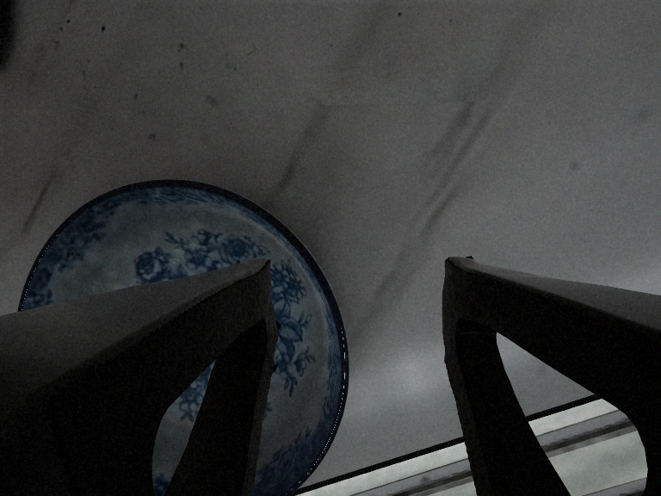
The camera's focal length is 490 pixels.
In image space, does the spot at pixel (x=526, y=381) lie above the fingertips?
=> No.
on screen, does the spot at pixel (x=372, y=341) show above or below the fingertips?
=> Below.
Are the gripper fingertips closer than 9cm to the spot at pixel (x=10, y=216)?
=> No.
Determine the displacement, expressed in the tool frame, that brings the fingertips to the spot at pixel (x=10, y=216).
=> Left: 15.3cm, down: 3.4cm and forward: 12.9cm.
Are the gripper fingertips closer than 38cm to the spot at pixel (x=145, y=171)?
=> Yes.
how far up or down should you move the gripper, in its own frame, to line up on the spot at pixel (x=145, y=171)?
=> Down: 1.2cm.
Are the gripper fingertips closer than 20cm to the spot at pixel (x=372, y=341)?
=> Yes.
